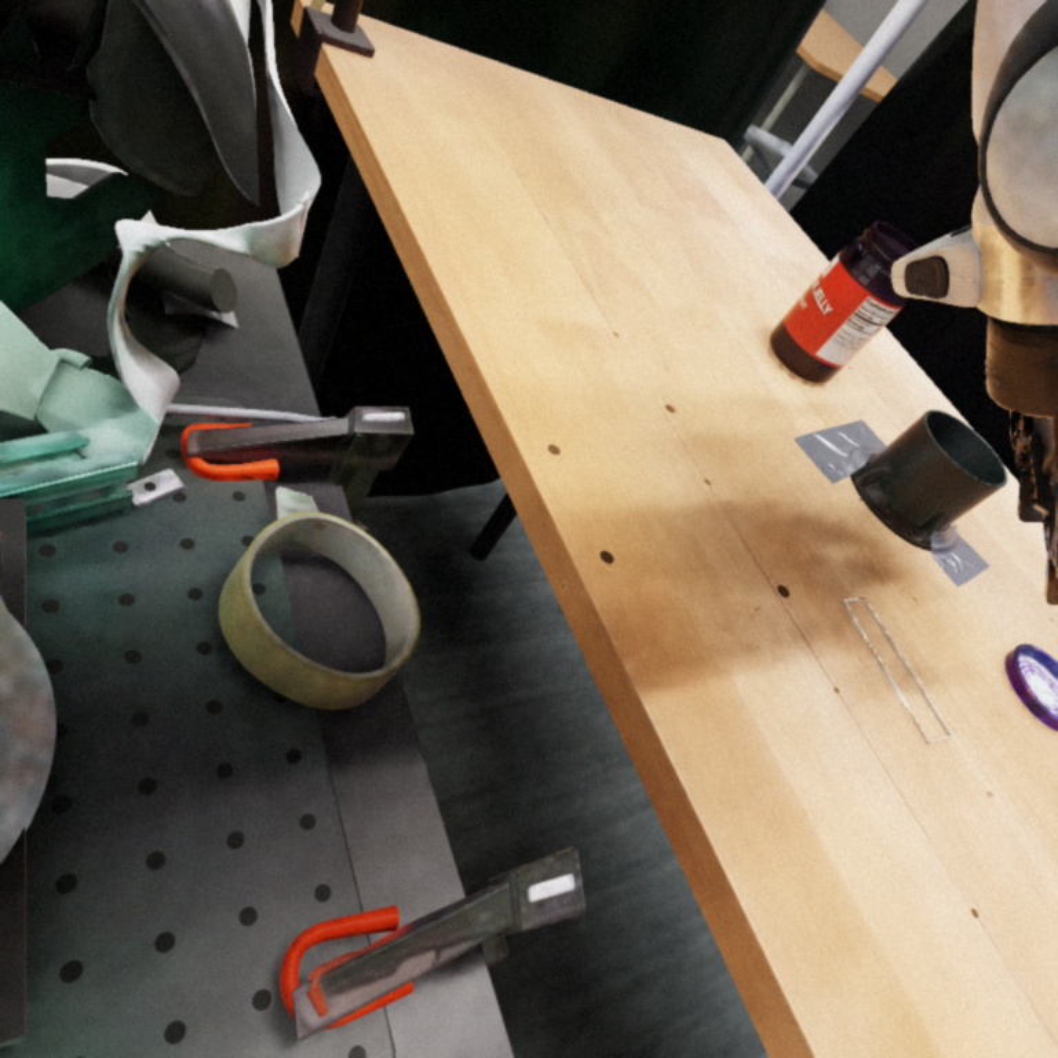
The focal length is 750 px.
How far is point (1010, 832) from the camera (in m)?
0.44
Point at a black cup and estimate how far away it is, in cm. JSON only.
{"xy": [931, 460], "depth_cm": 57.0}
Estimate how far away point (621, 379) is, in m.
0.55
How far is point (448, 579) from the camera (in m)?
1.48
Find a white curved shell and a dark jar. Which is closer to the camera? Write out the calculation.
White curved shell: pixel (190, 72), depth: about 25.5 cm
Dark jar: pixel (817, 336), depth: about 65.2 cm
Compare the depths: 25.5 < 65.2
Answer: white curved shell
